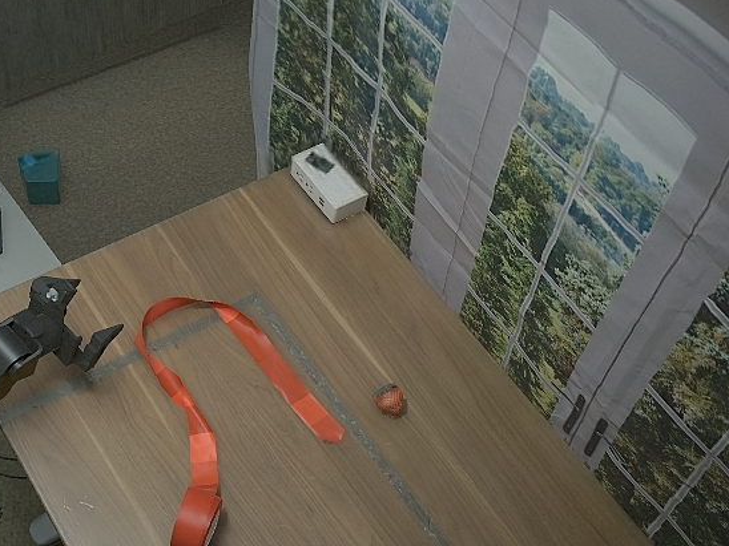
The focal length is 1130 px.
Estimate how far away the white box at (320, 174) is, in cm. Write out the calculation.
Real size ≈ 14.7 cm
Edge pixels: (302, 152), (354, 213)
Apparent size = √((354 − 302)² + (213 − 152)²) = 80 px
Distance = focal length × real size / apparent size = 1130 × 14.7 / 80 = 207.6 cm
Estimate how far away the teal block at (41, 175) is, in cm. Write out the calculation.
Real size ≈ 15.8 cm
Edge pixels: (37, 146), (45, 204)
Apparent size = √((45 − 37)² + (204 − 146)²) = 59 px
Distance = focal length × real size / apparent size = 1130 × 15.8 / 59 = 302.6 cm
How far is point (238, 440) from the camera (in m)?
1.73
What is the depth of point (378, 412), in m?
1.77
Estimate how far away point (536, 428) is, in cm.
176.7
